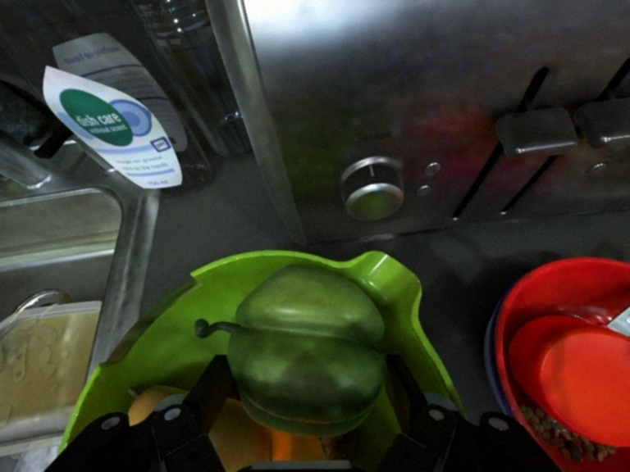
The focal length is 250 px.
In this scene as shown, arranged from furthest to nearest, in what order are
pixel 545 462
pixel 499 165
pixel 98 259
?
pixel 98 259, pixel 499 165, pixel 545 462

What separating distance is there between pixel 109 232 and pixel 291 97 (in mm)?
418

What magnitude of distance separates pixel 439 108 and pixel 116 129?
0.742 ft

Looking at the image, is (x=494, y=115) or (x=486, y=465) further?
(x=494, y=115)

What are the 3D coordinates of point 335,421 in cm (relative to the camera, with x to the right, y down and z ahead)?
(0.9, 8.0, 10.9)

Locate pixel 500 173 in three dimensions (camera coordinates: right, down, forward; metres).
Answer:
(0.108, -0.036, 0.146)

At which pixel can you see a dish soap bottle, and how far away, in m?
(128, 112), 0.185 m

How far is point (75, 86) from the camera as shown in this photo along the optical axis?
16.3cm

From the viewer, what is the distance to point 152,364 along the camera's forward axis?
0.163m

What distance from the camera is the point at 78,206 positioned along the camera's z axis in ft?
1.072

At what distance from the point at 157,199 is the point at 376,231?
246mm

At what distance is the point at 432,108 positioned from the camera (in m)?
0.111

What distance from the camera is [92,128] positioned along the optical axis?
0.193 m

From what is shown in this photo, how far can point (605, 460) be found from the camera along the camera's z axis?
0.154 m

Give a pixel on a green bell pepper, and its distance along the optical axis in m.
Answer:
(316,319), 0.118 m

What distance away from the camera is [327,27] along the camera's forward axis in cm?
8.8

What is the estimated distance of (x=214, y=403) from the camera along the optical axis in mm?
116

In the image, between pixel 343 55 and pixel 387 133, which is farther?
pixel 387 133

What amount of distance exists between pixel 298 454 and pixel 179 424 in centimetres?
7.4

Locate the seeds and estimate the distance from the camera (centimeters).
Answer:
[574,446], 15.4 centimeters
